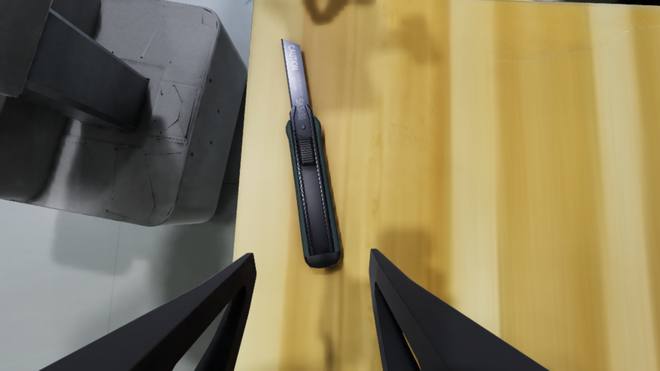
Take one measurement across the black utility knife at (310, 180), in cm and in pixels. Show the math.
Real size ≈ 22.4 cm
Edges: (288, 41), (324, 267)
Size in pixels = sqrt((324 - 288)^2 + (267 - 41)^2) = 229 px
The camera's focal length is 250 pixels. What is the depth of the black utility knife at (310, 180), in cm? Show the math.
Depth = focal length * real size / size in pixels = 250 * 22.4 / 229 = 24.5 cm
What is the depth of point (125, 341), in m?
0.06
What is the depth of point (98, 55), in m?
0.43
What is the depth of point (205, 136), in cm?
58.2
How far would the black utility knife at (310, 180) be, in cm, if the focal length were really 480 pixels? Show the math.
Depth = focal length * real size / size in pixels = 480 * 22.4 / 229 = 47.0 cm
